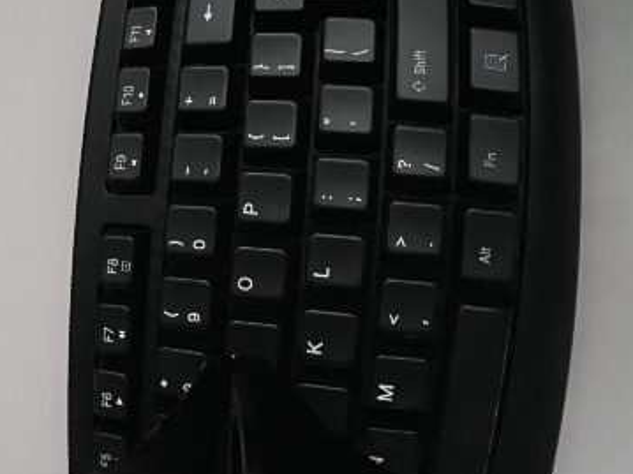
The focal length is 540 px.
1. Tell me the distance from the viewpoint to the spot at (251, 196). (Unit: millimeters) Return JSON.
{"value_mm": 137}
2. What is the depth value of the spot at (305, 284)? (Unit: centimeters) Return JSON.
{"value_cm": 13.6}
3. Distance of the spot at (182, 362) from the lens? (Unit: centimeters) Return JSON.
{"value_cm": 13.7}
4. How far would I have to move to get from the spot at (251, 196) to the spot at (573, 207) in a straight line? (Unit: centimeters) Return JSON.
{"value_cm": 8.7}
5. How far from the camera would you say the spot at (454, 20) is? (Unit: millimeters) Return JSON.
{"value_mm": 139}
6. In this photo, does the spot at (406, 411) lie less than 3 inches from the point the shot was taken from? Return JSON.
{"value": false}
